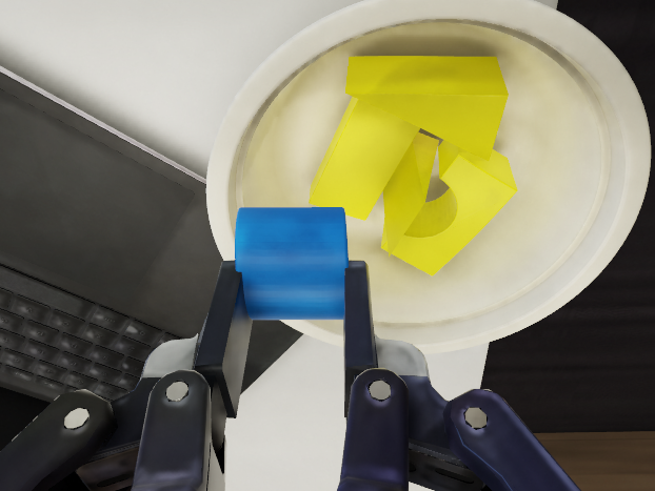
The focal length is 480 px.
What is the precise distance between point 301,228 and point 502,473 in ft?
0.247

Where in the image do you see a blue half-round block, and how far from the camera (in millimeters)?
(282,263), 128 millimeters

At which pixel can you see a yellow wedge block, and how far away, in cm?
(461, 113), 17.3 cm

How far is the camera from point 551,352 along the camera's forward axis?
4.913 ft

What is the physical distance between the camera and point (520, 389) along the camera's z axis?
1.628 metres

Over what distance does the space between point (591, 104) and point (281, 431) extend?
1.075 feet

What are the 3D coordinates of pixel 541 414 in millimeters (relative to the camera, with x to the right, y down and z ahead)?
(784, 620, 1727)

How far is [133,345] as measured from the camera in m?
0.295

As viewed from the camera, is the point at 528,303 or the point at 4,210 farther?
the point at 4,210

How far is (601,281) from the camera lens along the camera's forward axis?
50.98 inches

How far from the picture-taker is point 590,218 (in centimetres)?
18.2

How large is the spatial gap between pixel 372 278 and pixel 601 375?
165.5 centimetres

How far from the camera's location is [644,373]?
1558 millimetres

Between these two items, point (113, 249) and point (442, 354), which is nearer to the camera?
point (113, 249)

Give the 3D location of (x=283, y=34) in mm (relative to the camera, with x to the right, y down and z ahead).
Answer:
(-17, -84, 189)

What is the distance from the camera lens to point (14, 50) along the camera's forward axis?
0.196m

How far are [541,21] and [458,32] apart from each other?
57 mm

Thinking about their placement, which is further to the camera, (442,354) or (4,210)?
(442,354)

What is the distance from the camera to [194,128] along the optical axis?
21.7 cm
